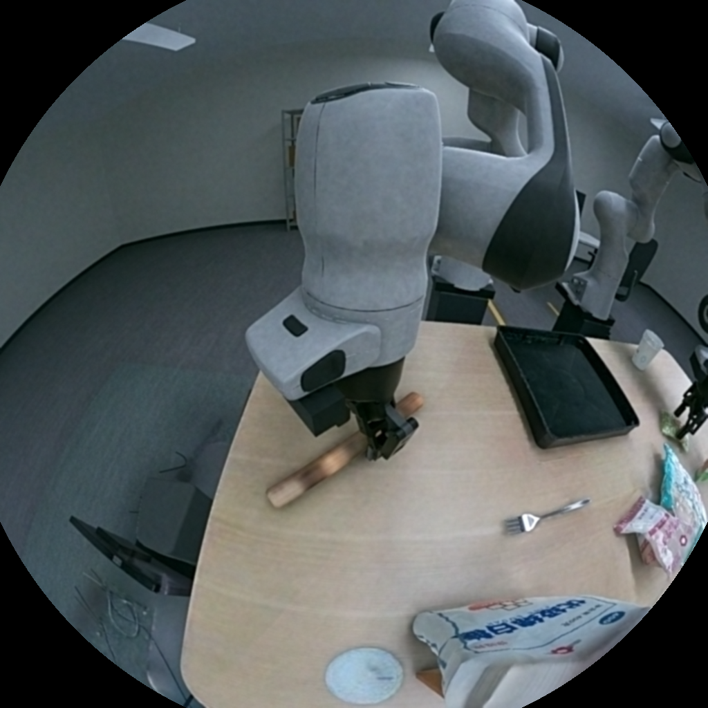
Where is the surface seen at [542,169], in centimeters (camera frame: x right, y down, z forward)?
(12.2, -12.0, 11.6)

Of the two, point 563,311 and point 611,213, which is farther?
point 563,311

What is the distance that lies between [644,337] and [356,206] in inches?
33.76

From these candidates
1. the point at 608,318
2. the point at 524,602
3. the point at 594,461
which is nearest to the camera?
the point at 524,602

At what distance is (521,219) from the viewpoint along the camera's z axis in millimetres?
126

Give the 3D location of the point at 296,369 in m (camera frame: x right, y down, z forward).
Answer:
(-0.032, 0.009, 0.148)

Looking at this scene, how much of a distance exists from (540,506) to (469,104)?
0.72m

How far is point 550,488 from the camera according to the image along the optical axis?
277 millimetres

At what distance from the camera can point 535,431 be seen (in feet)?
1.11

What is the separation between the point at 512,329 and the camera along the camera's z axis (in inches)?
19.75

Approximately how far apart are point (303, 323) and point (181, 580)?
100.4cm

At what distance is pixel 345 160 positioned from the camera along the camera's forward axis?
0.328ft

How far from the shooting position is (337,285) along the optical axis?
0.15 metres

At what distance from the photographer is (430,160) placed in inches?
4.17

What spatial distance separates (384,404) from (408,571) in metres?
0.19

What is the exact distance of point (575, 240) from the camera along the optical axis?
0.12 meters

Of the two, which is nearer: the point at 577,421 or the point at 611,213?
the point at 577,421
